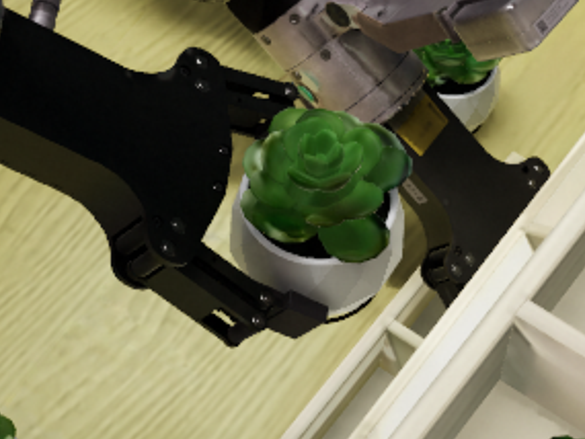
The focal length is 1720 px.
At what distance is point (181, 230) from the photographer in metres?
0.588

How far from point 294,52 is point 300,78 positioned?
1.6cm

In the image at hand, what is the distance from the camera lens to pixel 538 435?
1.831 feet

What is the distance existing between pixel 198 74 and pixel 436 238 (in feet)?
0.969

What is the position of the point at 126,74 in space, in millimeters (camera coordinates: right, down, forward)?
(-58, -50, 601)

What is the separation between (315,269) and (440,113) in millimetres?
296

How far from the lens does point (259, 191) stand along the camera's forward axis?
23.34 inches

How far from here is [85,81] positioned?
589 millimetres

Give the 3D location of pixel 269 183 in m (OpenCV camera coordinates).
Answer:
(-0.008, -0.012, 0.598)

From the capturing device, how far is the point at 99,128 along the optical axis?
58.4cm

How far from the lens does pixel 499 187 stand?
2.934 feet

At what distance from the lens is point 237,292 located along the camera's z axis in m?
0.599

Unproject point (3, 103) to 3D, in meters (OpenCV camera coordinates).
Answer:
(-0.094, -0.038, 0.564)

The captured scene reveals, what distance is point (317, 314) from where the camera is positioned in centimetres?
61.5

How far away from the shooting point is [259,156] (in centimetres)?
61.5

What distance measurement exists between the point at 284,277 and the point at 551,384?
0.111 m

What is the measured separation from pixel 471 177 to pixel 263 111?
0.270m
